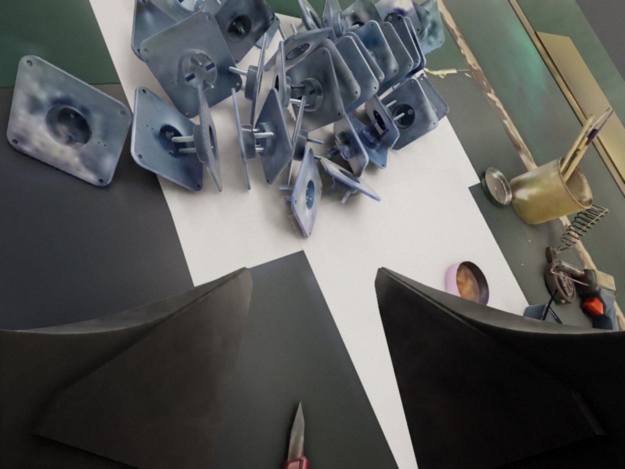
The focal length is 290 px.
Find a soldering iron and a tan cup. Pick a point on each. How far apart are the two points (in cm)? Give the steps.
Soldering iron: at (595, 283), depth ≈ 48.1 cm
Tan cup: at (547, 201), depth ≈ 45.5 cm
Difference in the image plane ≈ 16.5 cm
Depth difference = 48.1 − 45.5 = 2.6 cm
Straight-line distance = √(difference in the image plane² + depth difference²) = √(16.5² + 2.6²) = 16.7 cm
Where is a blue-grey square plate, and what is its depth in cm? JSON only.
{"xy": [309, 175], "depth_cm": 26.5}
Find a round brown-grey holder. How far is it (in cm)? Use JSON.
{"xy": [572, 298], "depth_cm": 46.6}
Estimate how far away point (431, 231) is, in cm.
37.8
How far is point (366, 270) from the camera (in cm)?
31.1
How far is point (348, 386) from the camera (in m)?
0.263
